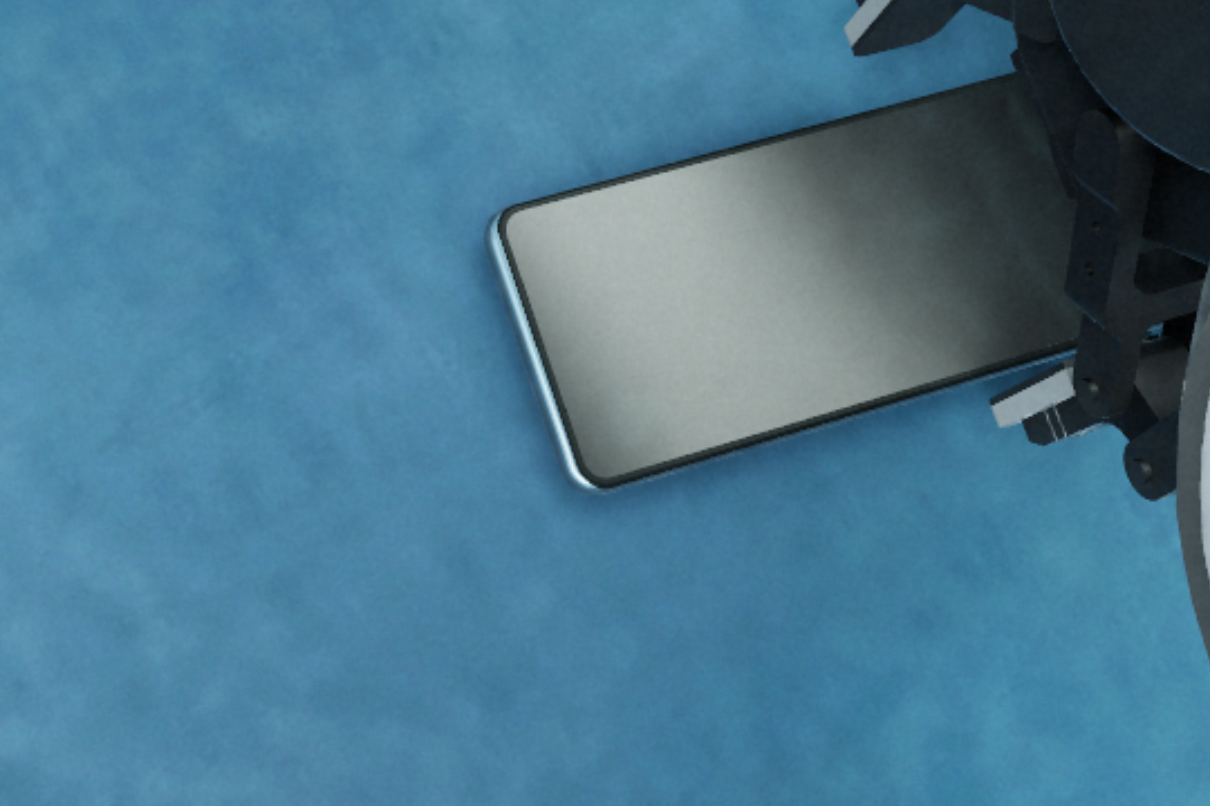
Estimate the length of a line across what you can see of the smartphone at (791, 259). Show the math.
True size ≈ 7.2 cm
Opposite edges: (756, 141), (841, 423)
Size in pixels = √((841 - 756)² + (423 - 141)²) = 295 px
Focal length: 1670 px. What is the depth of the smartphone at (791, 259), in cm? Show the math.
Distance from the camera = focal length × true size / size in pixels = 1670 × 7.2 / 295 = 40.8 cm
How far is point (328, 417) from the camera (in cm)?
38.7
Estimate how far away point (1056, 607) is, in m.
0.393
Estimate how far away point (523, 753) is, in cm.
37.2
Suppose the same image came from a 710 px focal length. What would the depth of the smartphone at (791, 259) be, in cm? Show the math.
Distance from the camera = focal length × true size / size in pixels = 710 × 7.2 / 295 = 17.3 cm
